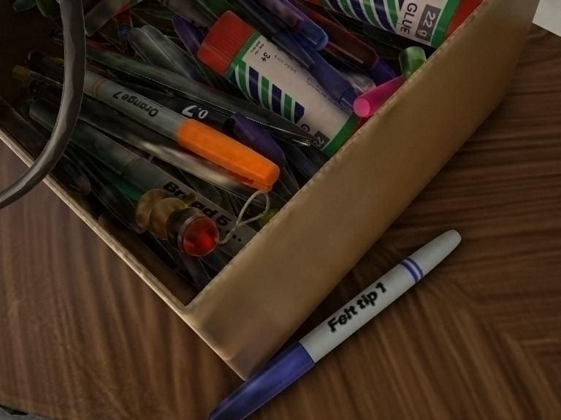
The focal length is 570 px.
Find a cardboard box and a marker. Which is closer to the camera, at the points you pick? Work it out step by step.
Cardboard box: at (302, 257), depth ≈ 20.0 cm
Marker: at (293, 368), depth ≈ 23.7 cm
Comparison: 20.0 < 23.7
Closer to the camera: cardboard box
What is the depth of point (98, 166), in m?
0.250
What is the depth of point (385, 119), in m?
0.181
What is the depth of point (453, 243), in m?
0.257
